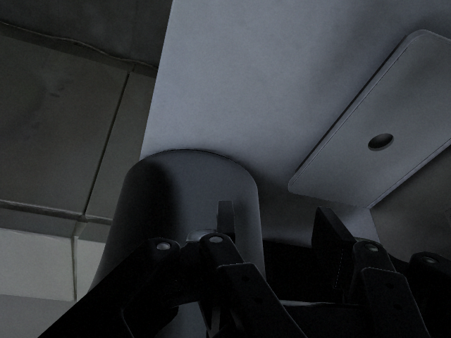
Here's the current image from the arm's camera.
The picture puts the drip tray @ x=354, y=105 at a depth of 25 cm.
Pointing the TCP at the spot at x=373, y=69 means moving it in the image up.
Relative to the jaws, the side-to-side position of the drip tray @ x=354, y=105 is 8 cm to the right.
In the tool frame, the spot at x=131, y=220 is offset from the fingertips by 10 cm to the left, 5 cm down and 10 cm forward.
